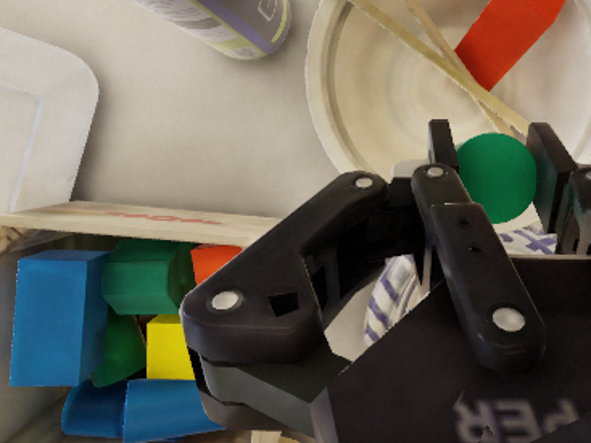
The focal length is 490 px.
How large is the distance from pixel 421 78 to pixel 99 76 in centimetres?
18.5

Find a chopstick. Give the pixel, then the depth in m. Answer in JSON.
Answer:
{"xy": [421, 45], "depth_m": 0.225}

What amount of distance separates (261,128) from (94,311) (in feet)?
0.414

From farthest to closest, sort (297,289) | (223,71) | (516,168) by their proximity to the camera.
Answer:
(223,71) → (516,168) → (297,289)

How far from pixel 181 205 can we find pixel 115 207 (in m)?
0.034

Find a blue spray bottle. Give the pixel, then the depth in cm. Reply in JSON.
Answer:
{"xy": [234, 2], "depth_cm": 19.8}

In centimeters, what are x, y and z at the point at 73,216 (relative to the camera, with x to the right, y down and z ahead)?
(-10.3, -0.5, 27.1)

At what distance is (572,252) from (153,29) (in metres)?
0.262

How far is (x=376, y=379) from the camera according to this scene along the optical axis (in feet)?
0.251

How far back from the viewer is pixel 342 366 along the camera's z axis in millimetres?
86

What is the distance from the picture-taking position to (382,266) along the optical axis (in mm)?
128

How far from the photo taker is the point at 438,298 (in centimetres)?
8.9

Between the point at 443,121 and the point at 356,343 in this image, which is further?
the point at 356,343

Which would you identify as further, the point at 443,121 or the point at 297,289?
the point at 443,121

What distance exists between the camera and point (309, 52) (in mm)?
225

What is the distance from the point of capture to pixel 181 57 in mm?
297

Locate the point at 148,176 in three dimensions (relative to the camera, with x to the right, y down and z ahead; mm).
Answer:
(-81, -29, 312)

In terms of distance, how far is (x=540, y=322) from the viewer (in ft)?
0.230

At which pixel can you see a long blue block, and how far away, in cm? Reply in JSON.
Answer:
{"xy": [57, 306], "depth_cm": 26.4}

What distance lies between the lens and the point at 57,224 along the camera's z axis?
0.845ft
